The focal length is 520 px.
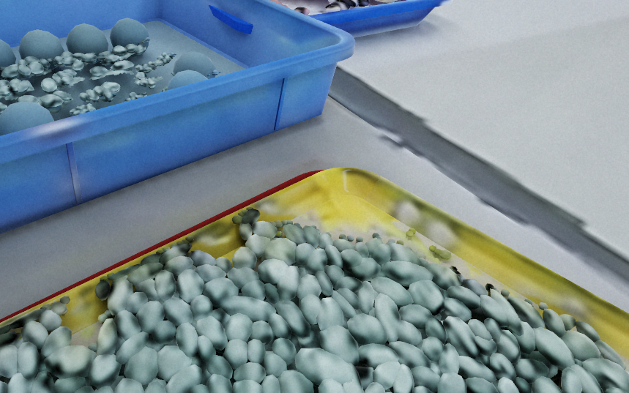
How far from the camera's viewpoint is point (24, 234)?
241 millimetres

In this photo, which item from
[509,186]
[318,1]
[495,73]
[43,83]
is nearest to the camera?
[509,186]

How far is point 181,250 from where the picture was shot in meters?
0.22

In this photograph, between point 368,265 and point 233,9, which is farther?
point 233,9

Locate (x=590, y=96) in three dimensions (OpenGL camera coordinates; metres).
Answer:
(0.223, 0.081, -0.421)

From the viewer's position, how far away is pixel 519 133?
0.36 meters

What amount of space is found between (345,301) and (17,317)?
4.78 inches

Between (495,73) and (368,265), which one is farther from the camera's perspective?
(495,73)

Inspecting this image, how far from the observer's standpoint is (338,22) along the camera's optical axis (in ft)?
1.42

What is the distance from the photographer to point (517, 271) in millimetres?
227

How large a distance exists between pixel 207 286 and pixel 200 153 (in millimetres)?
115

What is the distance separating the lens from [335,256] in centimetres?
22.0

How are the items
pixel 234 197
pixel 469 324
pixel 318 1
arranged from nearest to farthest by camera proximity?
1. pixel 469 324
2. pixel 234 197
3. pixel 318 1

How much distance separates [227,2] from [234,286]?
283mm

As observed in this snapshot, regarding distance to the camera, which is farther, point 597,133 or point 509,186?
point 597,133

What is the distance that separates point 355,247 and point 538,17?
1.614 feet

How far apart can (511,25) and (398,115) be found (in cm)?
27.3

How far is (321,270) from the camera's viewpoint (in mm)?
214

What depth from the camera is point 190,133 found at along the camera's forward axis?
0.28 m

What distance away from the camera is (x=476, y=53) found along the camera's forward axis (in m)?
0.48

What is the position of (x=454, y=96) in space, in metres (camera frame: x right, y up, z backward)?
(0.109, 0.078, -0.403)

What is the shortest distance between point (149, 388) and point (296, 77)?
0.21 meters

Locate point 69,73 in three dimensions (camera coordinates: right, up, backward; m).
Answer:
(-0.164, 0.083, -0.344)
